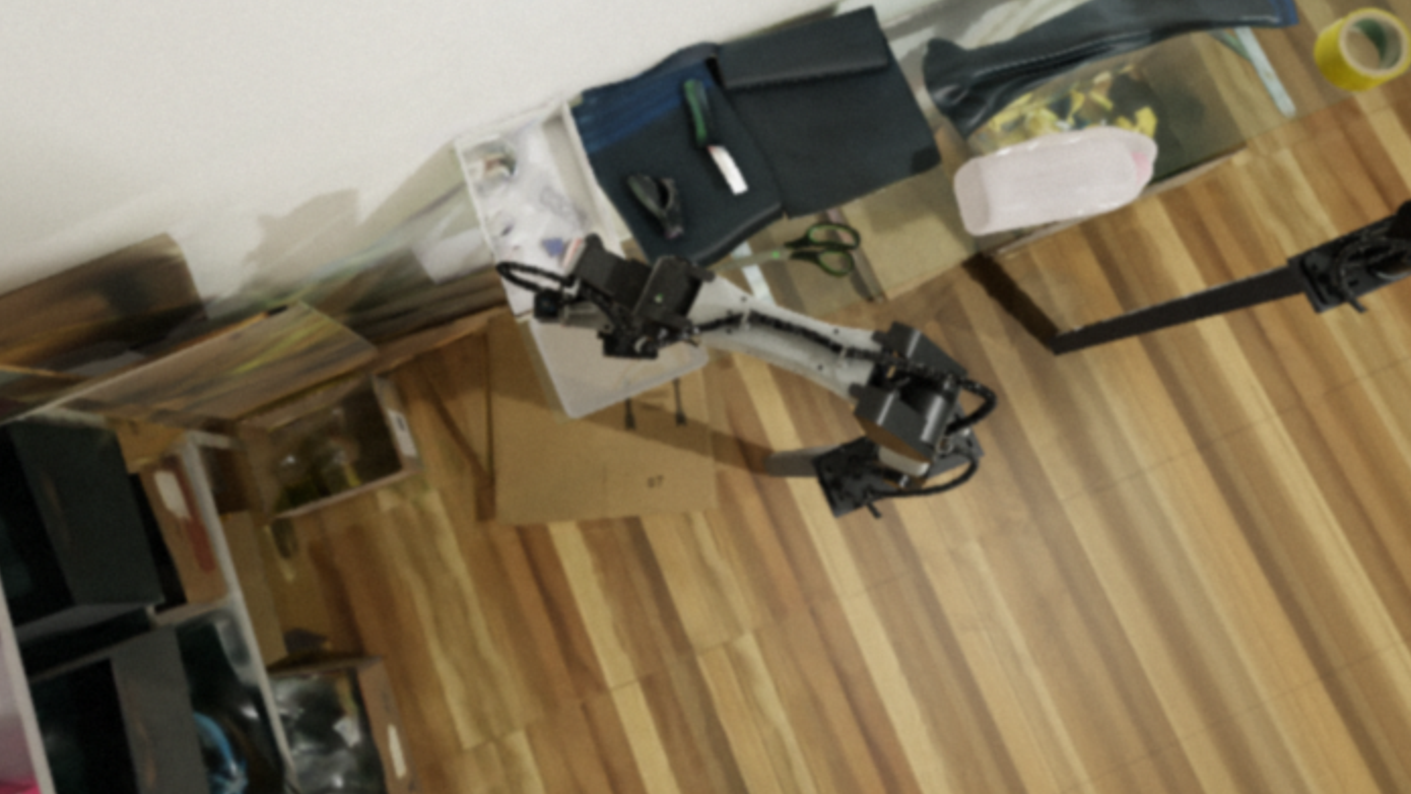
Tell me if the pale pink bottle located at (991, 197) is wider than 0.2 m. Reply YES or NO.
NO
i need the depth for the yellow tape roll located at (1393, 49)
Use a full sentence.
The distance from the camera to the yellow tape roll located at (1393, 49) is 1.35 m.
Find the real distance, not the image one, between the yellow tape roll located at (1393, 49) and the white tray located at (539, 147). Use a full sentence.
Measured in 3D, the distance from the yellow tape roll located at (1393, 49) to the white tray located at (539, 147) is 1.17 m.
